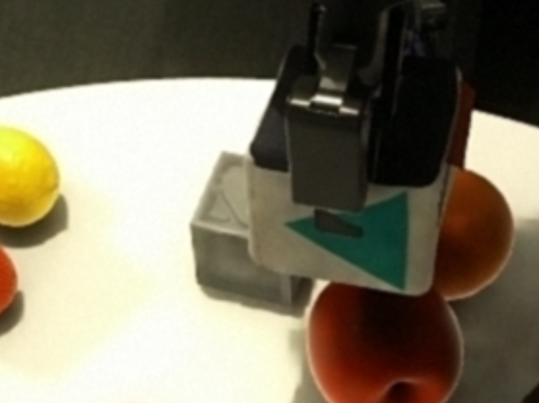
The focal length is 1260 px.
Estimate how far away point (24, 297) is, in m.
0.705
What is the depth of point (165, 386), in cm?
66.0
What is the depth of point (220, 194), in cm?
67.2
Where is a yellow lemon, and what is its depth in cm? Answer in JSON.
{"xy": [8, 179], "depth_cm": 69.9}
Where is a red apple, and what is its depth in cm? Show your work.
Pixel: (349, 353)
Endpoints: (308, 352), (463, 358)
Size in pixels = √((463 − 308)² + (358 − 352)²) = 155 px
True size ≈ 7.3 cm
Distance from the camera = focal length × true size ÷ size in pixels = 1260 × 7.3 ÷ 155 = 59.3 cm
